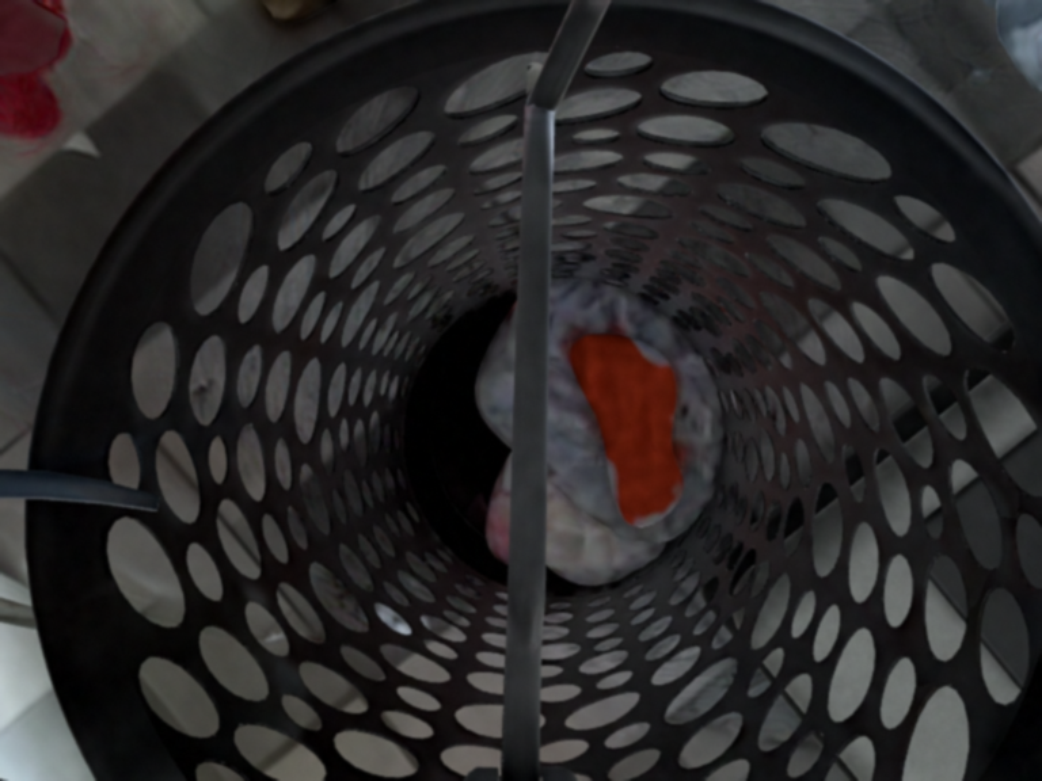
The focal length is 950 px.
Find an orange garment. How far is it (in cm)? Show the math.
Location: (642, 408)
Endpoints: (611, 333), (668, 513)
Size in the image = sqrt((668 - 611)**2 + (513 - 333)**2) = 189 px
Physical size ~ 16.4 cm
Depth = focal length * physical size / size in the image = 950 * 16.4 / 189 = 82.4 cm
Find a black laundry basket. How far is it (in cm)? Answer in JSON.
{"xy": [311, 95], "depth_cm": 37.3}
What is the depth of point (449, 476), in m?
0.908
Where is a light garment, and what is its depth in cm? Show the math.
Location: (590, 541)
Endpoints: (571, 581), (600, 523)
Size in the image = sqrt((600 - 571)**2 + (581 - 523)**2) = 65 px
Physical size ~ 6.3 cm
Depth = focal length * physical size / size in the image = 950 * 6.3 / 65 = 92.1 cm
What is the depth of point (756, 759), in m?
0.522
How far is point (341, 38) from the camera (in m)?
0.359
